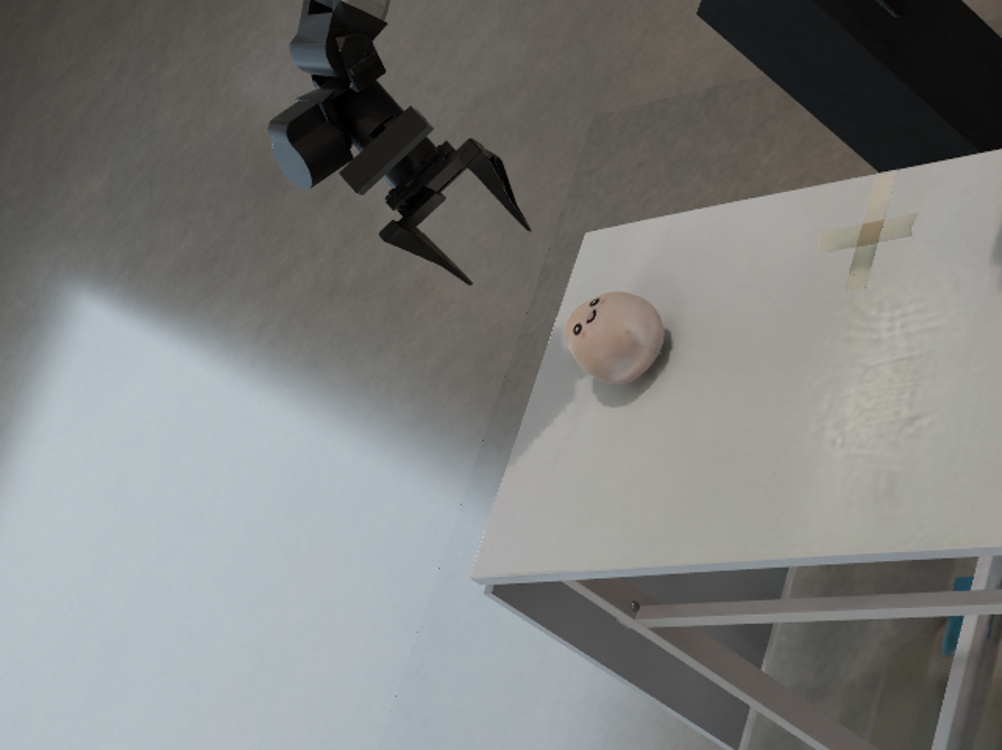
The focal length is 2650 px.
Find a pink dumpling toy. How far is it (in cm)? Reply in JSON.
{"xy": [631, 328], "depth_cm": 248.1}
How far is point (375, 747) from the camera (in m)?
3.764
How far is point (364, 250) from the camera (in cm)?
448.8
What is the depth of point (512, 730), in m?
3.571
